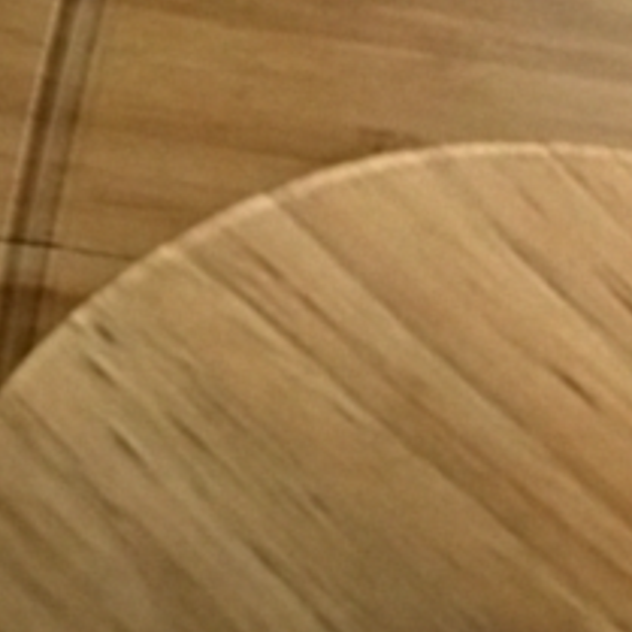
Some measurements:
From the lens, pixel column 485, row 612 is about 18.4 centimetres away.
Pixel column 98, row 77 appears at a camera distance of 30.7 centimetres.
Ranking pixel column 349, row 7 and pixel column 331, row 234 by depth, the farther comes out as pixel column 349, row 7.
Measured from the camera, pixel column 415, row 476 is 18.4 centimetres away.
The distance from the camera to pixel column 597, row 249 is 18.1 centimetres.
Measured from the camera, pixel column 34, row 630 is 18.7 centimetres away.
